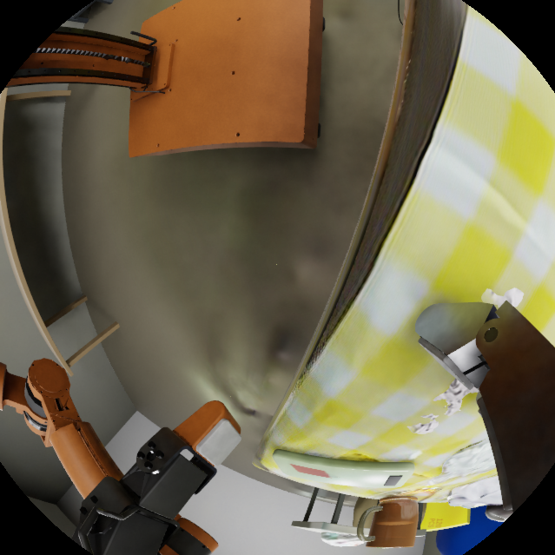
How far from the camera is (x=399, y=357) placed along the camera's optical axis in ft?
0.34

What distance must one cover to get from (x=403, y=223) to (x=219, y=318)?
1250 mm

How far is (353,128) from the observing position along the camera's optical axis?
633 millimetres

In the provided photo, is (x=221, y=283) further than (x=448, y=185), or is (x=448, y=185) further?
(x=221, y=283)

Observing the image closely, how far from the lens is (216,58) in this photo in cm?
38.8

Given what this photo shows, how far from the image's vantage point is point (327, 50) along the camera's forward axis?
51.4cm

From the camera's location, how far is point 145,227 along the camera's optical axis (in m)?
1.16

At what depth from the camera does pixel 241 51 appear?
0.37 metres

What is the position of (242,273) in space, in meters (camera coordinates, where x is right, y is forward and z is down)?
(-0.160, 1.050, -0.020)

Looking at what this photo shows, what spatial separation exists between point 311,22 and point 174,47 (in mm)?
409

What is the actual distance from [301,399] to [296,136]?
49.1 centimetres

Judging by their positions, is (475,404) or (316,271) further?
(316,271)

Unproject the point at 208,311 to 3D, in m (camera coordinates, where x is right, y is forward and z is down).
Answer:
(-0.395, 1.254, 0.192)

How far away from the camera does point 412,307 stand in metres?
0.09

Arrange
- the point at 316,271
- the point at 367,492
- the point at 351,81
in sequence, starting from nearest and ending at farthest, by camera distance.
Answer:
the point at 367,492, the point at 351,81, the point at 316,271

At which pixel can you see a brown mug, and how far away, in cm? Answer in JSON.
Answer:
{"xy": [388, 511], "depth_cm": 18.5}

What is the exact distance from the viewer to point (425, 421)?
118mm

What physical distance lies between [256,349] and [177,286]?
589 mm
